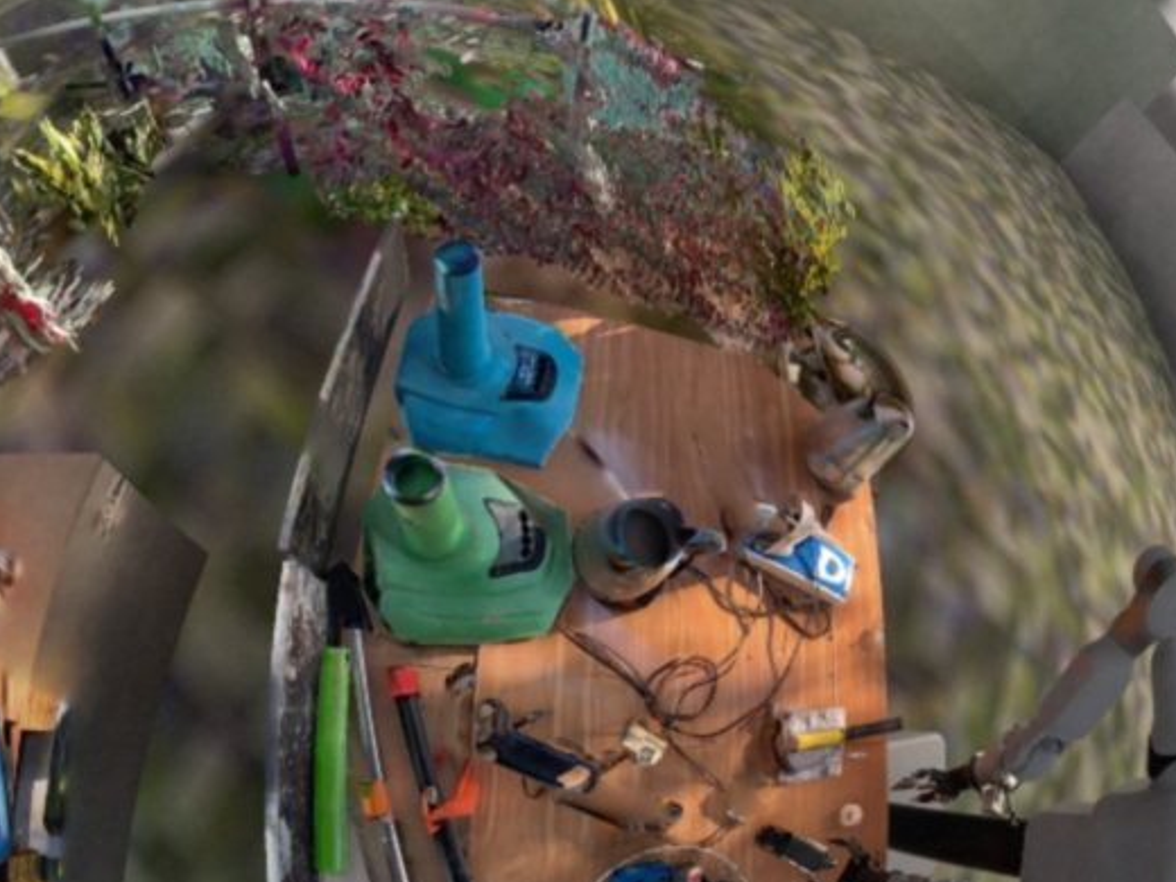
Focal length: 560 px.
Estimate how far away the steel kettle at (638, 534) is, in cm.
90.4
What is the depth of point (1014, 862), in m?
0.68
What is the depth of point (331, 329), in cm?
146.6
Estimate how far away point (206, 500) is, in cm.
126.8
